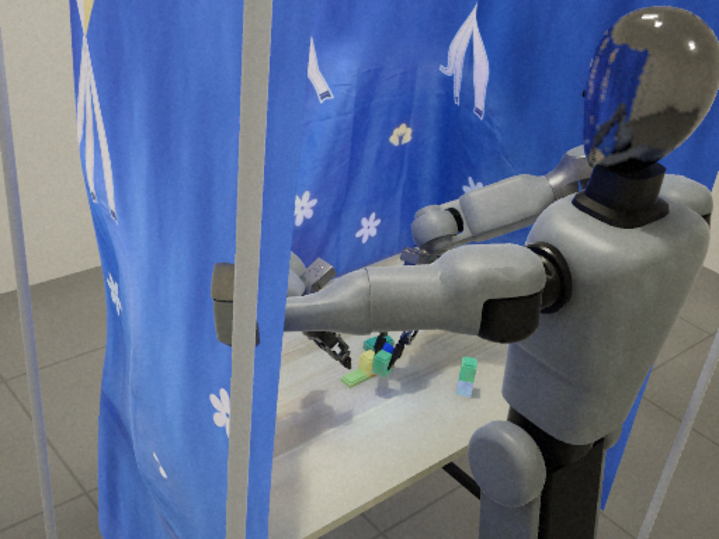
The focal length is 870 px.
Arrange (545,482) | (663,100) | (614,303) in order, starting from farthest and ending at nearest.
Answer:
1. (545,482)
2. (614,303)
3. (663,100)

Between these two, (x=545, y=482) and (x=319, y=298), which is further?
(x=545, y=482)

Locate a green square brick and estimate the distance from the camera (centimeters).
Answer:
(377, 367), 177.5 centimeters

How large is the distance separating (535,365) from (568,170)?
0.54 m

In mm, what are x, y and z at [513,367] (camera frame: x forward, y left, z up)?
(1395, -247, -157)

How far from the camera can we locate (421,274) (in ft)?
3.74

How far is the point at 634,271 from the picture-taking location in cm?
115.9

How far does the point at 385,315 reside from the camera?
3.698 feet

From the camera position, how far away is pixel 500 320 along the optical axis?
1146 mm

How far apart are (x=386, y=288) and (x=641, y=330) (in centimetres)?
38.5

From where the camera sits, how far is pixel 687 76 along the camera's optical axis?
3.571 ft

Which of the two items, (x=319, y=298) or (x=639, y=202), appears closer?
(x=319, y=298)

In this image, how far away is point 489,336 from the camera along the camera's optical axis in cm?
116.2

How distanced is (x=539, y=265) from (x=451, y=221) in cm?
61.9

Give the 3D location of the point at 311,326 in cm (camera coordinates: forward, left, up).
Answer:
(112.3, 6.3, -7.4)

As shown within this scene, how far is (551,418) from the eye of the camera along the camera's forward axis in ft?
4.47

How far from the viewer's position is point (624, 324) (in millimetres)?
1208

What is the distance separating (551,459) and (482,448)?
0.377 feet
